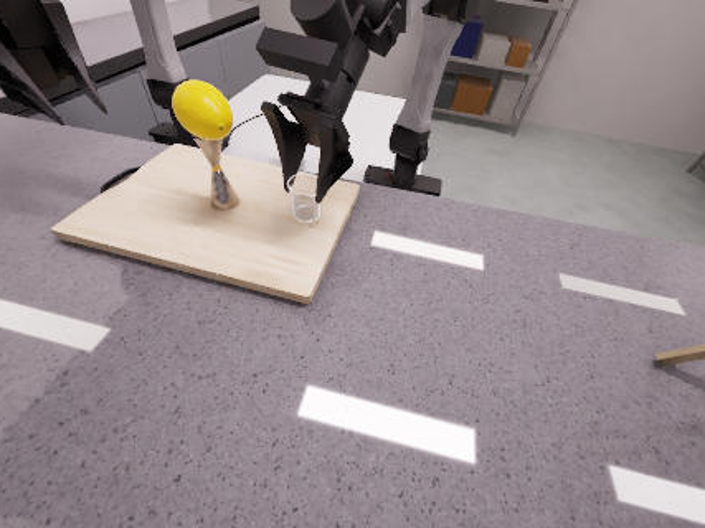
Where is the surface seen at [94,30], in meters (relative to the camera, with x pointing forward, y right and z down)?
(1.143, -0.908, -0.826)

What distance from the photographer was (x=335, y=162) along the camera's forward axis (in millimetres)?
436

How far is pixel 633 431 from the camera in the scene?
33.9cm

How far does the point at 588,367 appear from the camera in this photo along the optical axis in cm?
38.8

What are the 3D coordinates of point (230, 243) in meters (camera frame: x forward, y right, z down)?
(0.458, -0.174, -0.030)

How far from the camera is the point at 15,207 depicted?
50.0cm

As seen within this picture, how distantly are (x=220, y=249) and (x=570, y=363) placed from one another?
1.590ft

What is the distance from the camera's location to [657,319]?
450mm

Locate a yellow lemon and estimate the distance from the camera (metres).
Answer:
[190,101], 0.380 metres

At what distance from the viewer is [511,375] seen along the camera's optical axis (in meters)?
0.373

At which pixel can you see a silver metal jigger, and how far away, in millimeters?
(225, 197), 495 millimeters

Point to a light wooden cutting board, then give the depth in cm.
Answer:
(197, 238), 45.9 cm

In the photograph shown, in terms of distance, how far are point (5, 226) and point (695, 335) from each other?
100.1cm

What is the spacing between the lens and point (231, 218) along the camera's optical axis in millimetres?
495

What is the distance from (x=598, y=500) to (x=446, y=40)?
698mm

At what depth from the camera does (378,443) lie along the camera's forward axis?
313 mm

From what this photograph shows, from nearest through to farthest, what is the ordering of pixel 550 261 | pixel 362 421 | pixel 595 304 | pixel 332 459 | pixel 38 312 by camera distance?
pixel 332 459 → pixel 362 421 → pixel 38 312 → pixel 595 304 → pixel 550 261

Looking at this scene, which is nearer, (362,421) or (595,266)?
(362,421)

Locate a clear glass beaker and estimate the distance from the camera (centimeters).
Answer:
(306, 190), 49.1 centimeters

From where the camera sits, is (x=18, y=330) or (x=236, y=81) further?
(x=236, y=81)

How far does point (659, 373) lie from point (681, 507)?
0.154m
